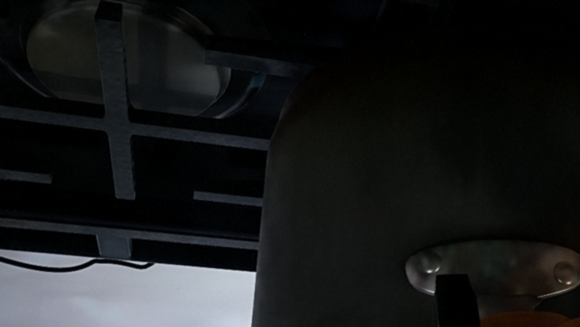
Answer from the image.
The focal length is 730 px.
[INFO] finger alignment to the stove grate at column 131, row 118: Left: 16cm and up: 1cm.
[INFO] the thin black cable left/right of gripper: Left.
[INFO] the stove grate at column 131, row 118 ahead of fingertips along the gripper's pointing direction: 19cm.
